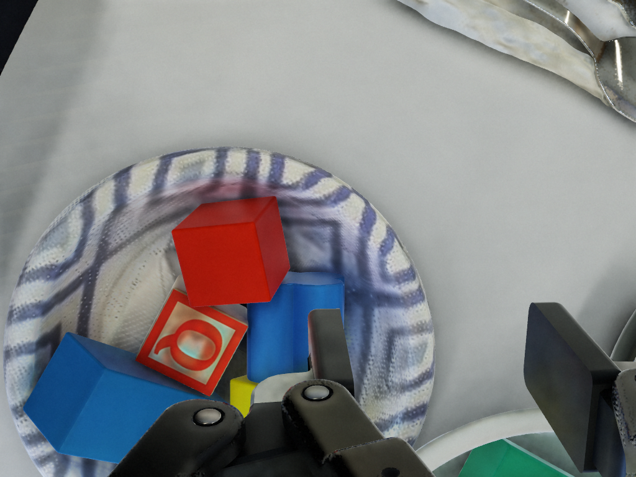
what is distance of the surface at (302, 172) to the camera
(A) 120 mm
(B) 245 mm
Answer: (B) 245 mm
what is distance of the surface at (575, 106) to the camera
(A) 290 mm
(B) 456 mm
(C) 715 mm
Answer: (A) 290 mm
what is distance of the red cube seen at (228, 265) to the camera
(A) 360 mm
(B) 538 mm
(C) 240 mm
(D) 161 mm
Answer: (C) 240 mm
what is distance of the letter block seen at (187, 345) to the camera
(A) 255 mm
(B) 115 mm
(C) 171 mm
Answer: (A) 255 mm
